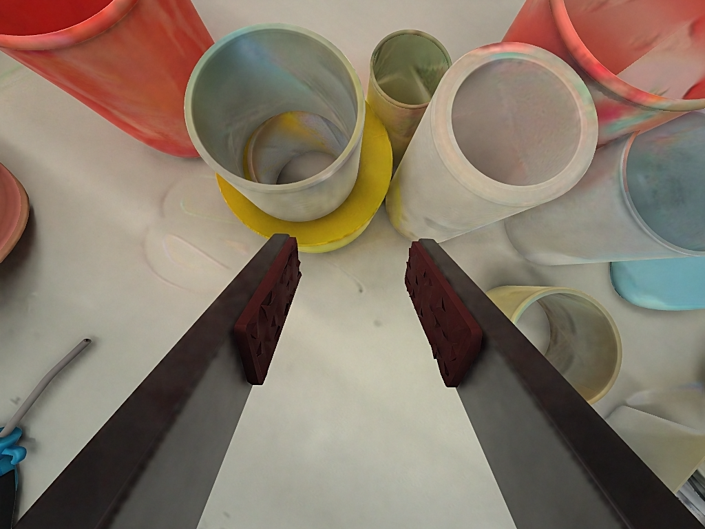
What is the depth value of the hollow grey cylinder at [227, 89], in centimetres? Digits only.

12.5

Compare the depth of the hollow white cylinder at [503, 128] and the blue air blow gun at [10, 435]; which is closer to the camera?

hollow white cylinder

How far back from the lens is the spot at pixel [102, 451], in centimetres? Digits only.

2.1

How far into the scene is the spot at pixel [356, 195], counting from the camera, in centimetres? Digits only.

16.2

